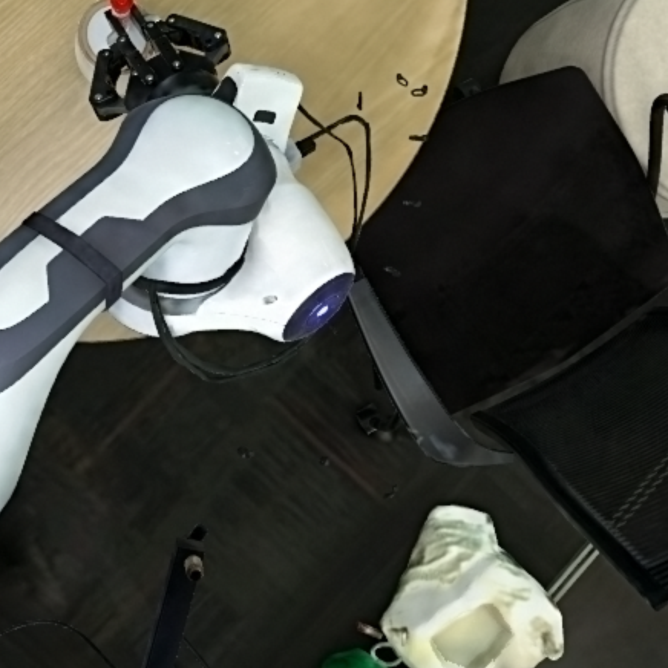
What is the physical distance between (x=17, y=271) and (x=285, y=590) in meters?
1.561

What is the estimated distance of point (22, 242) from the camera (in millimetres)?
455

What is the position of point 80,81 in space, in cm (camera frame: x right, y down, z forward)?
(-28.7, -28.5, 96.8)

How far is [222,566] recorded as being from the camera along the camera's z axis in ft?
6.097

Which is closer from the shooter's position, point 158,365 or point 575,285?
point 575,285

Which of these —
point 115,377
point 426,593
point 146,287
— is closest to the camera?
point 146,287

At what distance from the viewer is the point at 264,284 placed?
23.86 inches

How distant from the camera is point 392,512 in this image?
6.343 ft

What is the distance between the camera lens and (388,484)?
192.2 cm

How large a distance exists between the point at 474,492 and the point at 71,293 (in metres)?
1.626

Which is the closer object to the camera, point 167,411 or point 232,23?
point 232,23

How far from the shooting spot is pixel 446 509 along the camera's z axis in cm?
193.4

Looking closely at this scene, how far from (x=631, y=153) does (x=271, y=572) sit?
3.578 feet

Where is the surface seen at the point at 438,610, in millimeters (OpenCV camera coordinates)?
(209, 554, 1857)

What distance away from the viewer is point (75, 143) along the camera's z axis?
3.204ft

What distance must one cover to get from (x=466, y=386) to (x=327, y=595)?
28.16 inches

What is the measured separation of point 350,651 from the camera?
193.7cm
